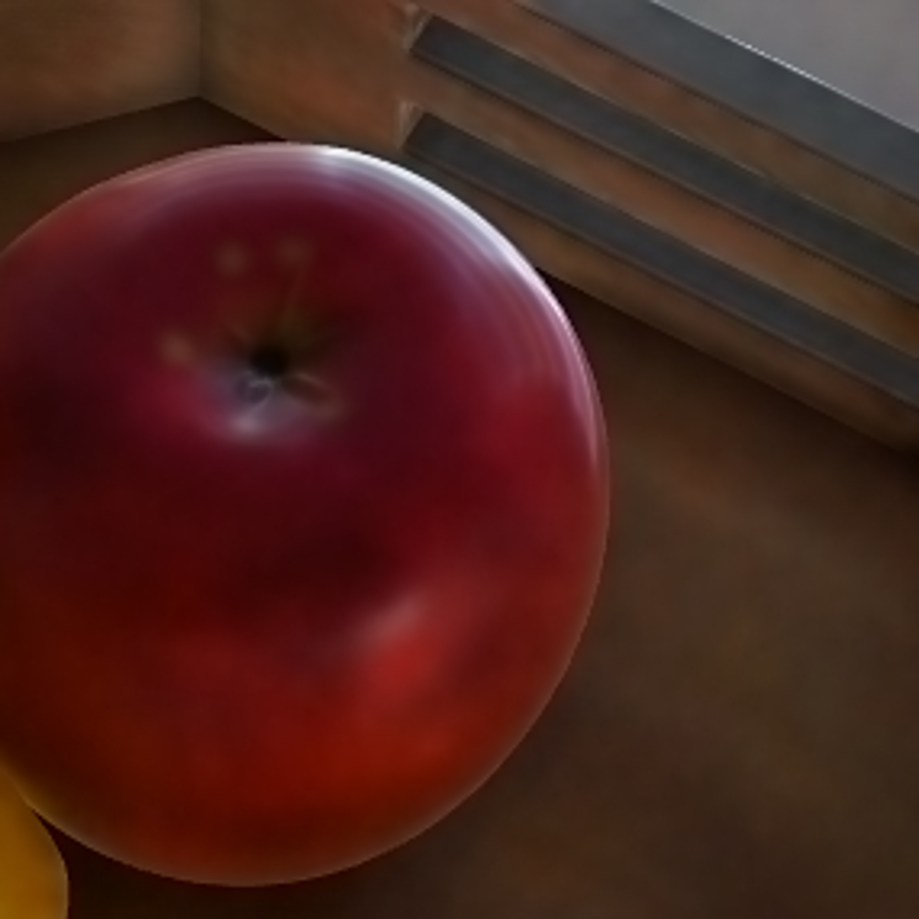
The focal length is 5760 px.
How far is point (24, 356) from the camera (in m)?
0.593
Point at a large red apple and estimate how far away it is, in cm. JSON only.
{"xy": [336, 417], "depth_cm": 58.8}
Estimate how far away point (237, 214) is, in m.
0.599
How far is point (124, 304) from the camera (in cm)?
59.4
